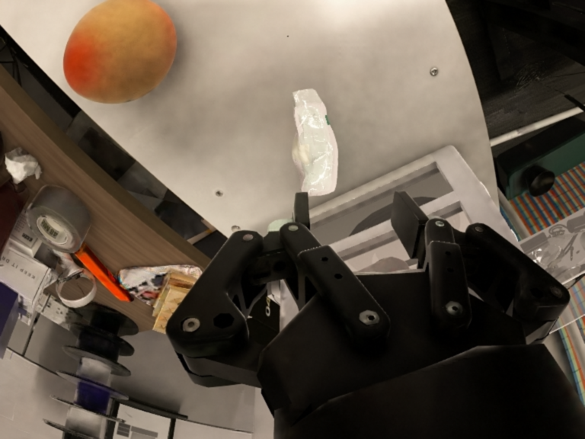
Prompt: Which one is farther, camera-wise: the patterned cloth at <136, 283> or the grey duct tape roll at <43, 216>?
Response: the patterned cloth

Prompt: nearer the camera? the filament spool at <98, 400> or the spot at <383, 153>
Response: the spot at <383, 153>

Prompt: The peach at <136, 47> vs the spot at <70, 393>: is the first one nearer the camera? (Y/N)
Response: Y

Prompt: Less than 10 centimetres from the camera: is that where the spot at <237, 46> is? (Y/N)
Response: N

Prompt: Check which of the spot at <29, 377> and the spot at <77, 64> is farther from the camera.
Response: the spot at <29, 377>

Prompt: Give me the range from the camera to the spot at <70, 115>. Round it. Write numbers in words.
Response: ninety-seven centimetres

